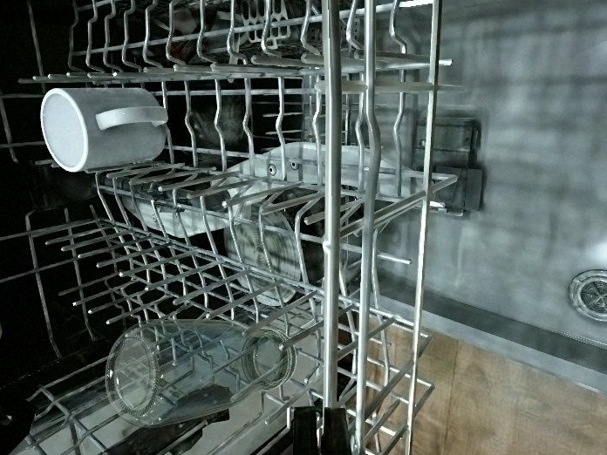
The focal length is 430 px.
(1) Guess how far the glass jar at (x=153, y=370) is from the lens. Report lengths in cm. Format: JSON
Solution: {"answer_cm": 28.8}
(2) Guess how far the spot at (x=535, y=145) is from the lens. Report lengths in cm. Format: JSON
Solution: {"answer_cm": 60.3}
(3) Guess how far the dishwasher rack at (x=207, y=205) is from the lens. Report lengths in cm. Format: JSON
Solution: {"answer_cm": 45.3}
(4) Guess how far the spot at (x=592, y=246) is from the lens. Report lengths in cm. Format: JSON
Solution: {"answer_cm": 58.4}
